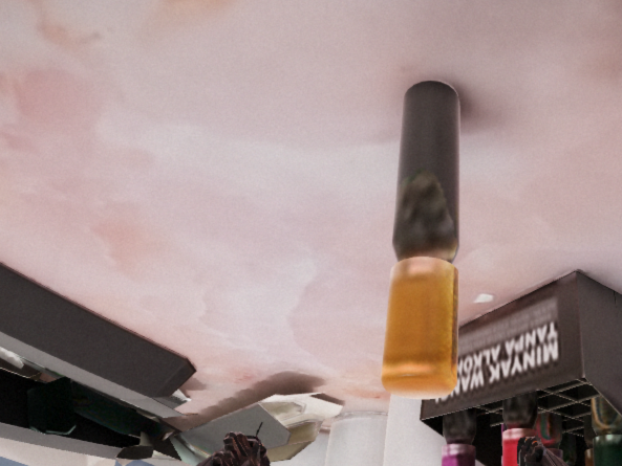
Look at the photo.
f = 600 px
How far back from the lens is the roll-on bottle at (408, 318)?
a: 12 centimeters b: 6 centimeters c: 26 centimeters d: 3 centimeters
a
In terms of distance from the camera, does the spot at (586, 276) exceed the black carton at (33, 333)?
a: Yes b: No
b
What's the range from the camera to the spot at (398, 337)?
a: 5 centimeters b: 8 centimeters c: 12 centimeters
c
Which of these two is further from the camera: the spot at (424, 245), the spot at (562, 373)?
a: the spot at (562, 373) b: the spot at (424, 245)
a
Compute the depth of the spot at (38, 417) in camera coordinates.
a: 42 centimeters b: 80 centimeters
a
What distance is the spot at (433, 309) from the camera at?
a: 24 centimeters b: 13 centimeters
b
